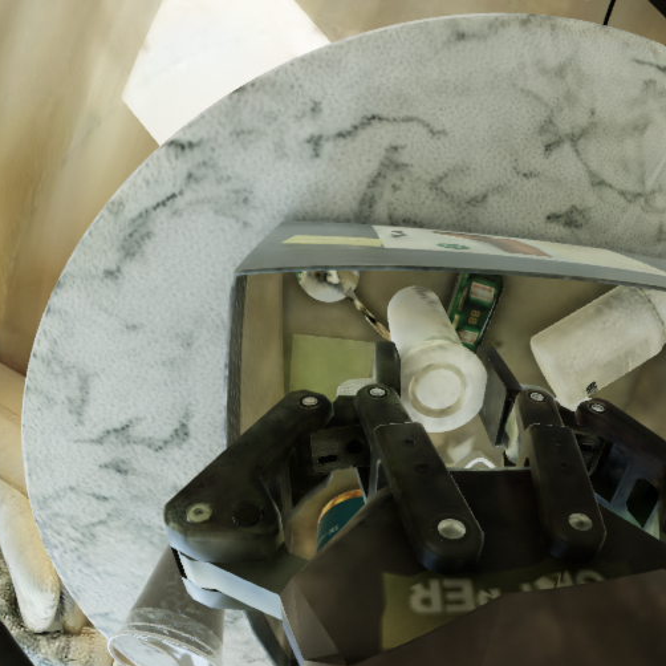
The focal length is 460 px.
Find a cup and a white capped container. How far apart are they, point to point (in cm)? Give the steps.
Cup: pixel (171, 622), depth ≈ 27.3 cm
White capped container: pixel (427, 320), depth ≈ 17.9 cm
Gap across the image ≈ 25.5 cm
Depth gap = 27.3 − 17.9 = 9.4 cm
Straight-line distance = √(gap across the image² + depth gap²) = √(25.5² + 9.4²) = 27.2 cm
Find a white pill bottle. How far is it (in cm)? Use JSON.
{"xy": [593, 361], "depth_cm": 24.7}
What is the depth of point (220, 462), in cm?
9.5
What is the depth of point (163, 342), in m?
0.287
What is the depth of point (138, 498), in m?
0.350
